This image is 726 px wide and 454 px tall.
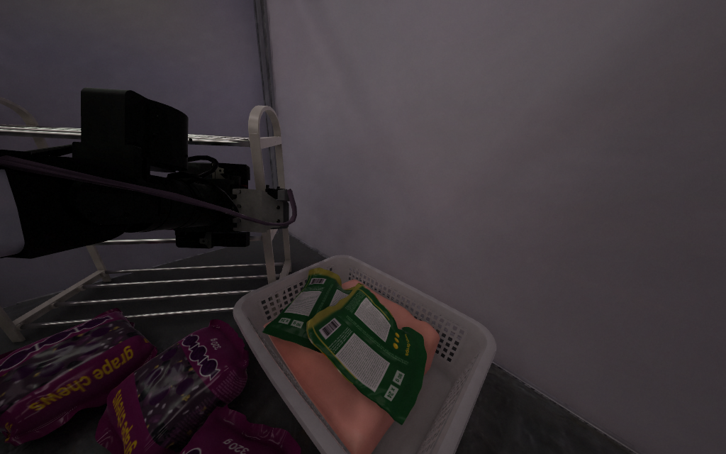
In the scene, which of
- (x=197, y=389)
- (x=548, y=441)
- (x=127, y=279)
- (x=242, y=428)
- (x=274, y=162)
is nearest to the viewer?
(x=242, y=428)

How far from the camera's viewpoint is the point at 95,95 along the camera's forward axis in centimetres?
17.7

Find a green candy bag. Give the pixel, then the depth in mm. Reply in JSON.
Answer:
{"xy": [381, 365], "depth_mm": 283}

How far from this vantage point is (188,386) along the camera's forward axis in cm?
27.2

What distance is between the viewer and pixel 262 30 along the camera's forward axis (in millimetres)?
675

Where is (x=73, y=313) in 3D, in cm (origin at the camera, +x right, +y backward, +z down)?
(-60.1, -45.2, 18.0)

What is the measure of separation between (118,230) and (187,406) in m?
0.226

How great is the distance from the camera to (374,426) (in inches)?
9.74

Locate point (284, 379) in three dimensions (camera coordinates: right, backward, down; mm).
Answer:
(-92, -256, 179)

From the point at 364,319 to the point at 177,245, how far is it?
29.8cm

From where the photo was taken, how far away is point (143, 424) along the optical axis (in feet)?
0.790

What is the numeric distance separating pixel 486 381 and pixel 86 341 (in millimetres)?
618

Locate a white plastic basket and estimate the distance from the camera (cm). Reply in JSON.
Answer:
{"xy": [439, 427], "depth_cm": 24.5}

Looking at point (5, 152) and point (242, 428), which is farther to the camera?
point (242, 428)

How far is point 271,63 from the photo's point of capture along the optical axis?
718mm

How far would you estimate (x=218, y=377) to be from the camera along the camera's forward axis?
0.283 m

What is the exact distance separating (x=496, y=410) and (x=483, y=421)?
0.032m

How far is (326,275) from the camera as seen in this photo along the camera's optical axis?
0.439m

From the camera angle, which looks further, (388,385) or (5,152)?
(388,385)
